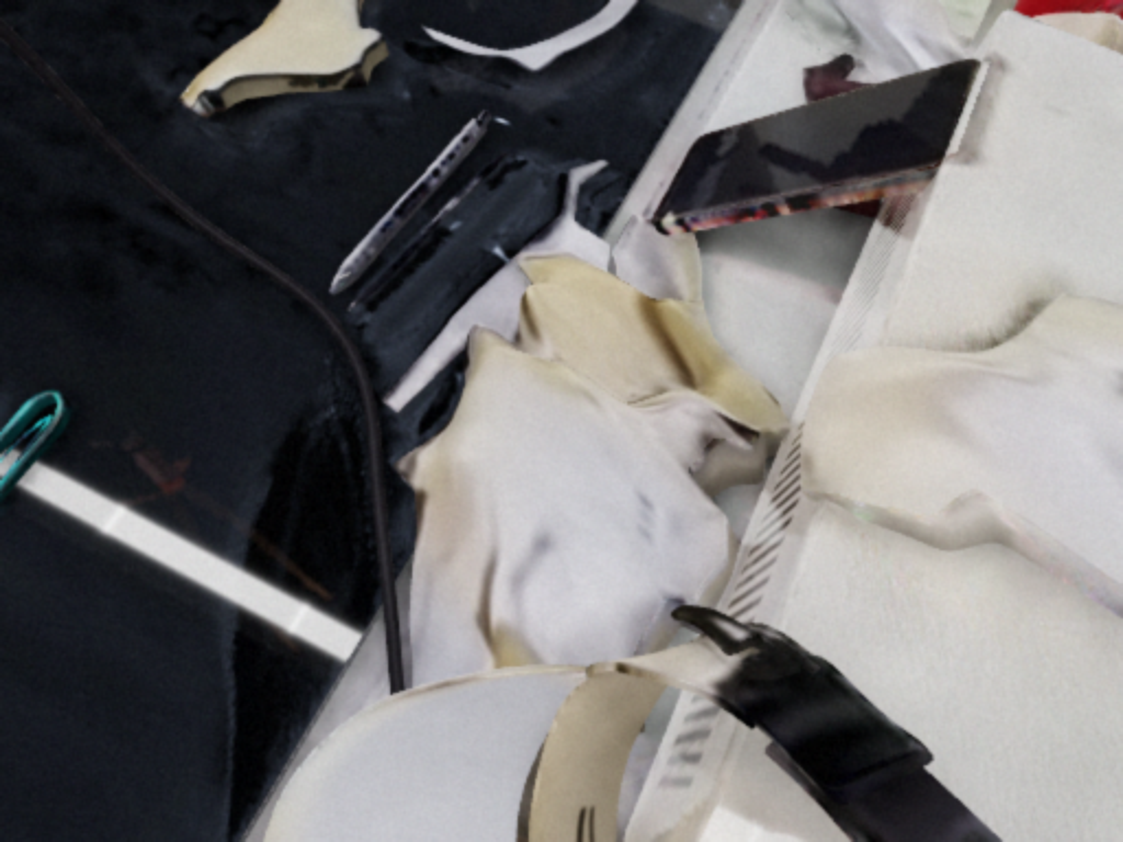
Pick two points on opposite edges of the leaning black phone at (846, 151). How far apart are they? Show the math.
Real size: about 15.1 cm
Edges: (658, 206), (958, 120)
Apparent size = sqrt((958 - 658)^2 + (206 - 120)^2) = 312 px
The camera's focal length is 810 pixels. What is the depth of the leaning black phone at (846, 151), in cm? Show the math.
Depth = focal length * real size / apparent size = 810 * 15.1 / 312 = 39.2 cm
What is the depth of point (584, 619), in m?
0.335
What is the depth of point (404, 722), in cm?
24.9
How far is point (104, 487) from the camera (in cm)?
35.2
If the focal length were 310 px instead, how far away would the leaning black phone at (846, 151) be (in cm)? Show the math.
Depth = focal length * real size / apparent size = 310 * 15.1 / 312 = 15.0 cm
